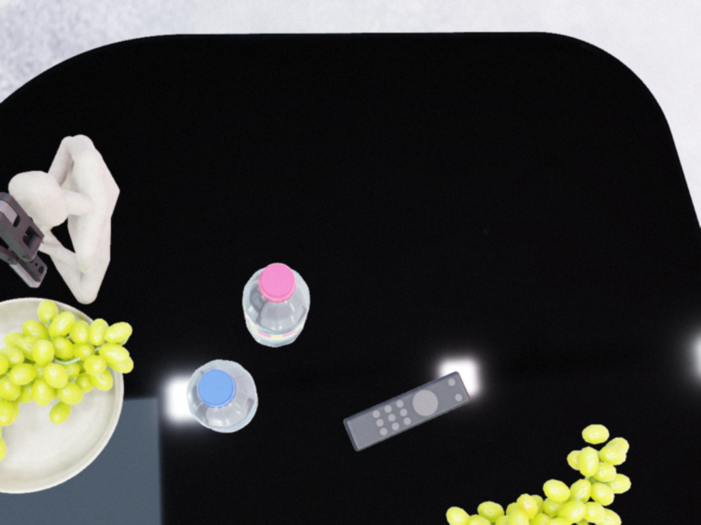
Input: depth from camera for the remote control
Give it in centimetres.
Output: 93.7
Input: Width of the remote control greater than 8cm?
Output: nope
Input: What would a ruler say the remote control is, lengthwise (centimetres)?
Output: 13.8
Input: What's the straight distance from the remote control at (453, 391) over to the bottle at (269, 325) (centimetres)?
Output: 25.6
